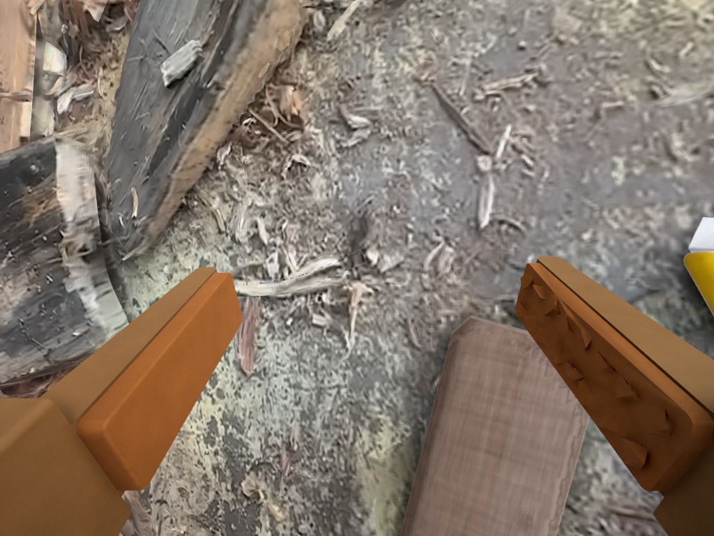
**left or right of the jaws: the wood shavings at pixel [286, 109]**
left

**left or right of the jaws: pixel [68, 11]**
left

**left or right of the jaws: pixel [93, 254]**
left

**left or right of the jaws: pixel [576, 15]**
right

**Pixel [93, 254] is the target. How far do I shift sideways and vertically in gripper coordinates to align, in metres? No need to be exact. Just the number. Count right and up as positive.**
[-0.16, -0.04]

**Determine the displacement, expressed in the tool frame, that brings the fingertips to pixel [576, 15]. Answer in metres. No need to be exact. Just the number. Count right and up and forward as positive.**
[0.08, 0.07, 0.10]

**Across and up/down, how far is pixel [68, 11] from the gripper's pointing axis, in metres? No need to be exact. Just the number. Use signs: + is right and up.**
[-0.20, 0.09]

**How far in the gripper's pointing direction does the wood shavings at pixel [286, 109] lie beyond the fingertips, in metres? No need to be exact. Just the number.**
0.13

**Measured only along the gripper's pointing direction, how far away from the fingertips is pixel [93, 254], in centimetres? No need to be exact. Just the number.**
11

